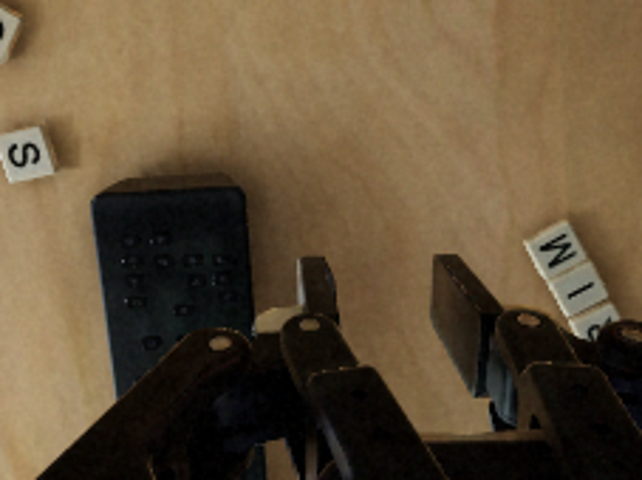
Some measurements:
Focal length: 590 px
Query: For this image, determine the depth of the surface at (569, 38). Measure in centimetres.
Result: approximately 21.2 cm
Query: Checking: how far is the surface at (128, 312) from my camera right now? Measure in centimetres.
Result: approximately 21.2 cm
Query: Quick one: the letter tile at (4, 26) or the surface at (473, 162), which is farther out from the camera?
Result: the surface at (473, 162)
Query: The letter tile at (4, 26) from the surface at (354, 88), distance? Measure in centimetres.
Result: approximately 12.5 cm
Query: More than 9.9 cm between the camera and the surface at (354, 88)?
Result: yes
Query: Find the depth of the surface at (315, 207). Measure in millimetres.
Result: approximately 229 mm
